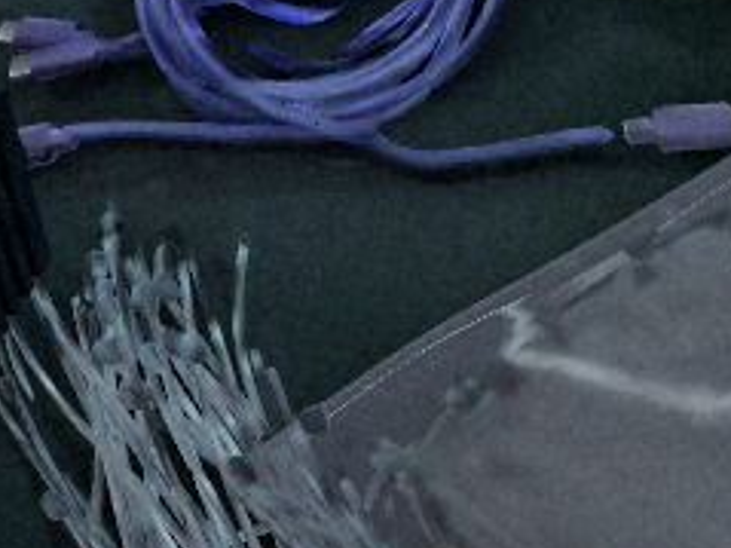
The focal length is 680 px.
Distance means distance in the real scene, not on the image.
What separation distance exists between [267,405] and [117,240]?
5.2 cm

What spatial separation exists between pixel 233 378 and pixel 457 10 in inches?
3.56

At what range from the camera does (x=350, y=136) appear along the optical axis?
140 mm

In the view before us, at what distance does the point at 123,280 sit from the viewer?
5.65 inches

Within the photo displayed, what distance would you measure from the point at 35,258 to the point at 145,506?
0.228ft

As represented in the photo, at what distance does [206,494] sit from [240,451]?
0.011 meters

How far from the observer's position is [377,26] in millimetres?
155

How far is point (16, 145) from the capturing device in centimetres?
7.3

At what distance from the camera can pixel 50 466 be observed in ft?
0.443

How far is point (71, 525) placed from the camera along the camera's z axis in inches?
5.07

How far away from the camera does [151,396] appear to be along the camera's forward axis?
137 millimetres

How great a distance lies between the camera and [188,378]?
137mm

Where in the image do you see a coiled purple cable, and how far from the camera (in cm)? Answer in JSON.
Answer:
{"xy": [240, 90], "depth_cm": 14.1}

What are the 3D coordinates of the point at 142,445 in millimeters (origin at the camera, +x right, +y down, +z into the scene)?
(-46, 35, 133)

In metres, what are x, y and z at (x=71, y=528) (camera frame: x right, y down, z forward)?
(-0.062, 0.053, 0.129)
